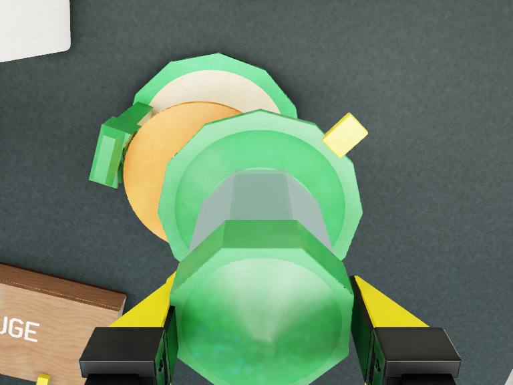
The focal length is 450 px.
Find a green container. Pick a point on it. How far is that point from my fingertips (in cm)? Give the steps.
Where the fingertips would meet: pixel (260, 284), depth ~ 17.6 cm
Green container: pixel (244, 234), depth ~ 15.3 cm
Ahead = object depth - fingertip depth = 15.3 - 17.6 = -2.3 cm
Right of the fingertips ~ -0.6 cm
Down from the fingertips ~ -2.1 cm
Straight-line distance = sqrt(ahead**2 + right**2 + down**2) = sqrt((-2.3)**2 + (-0.6)**2 + (-2.1)**2) = 3.2 cm
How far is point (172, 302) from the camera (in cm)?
15.3
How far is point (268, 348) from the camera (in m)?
0.148
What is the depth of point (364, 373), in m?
0.147
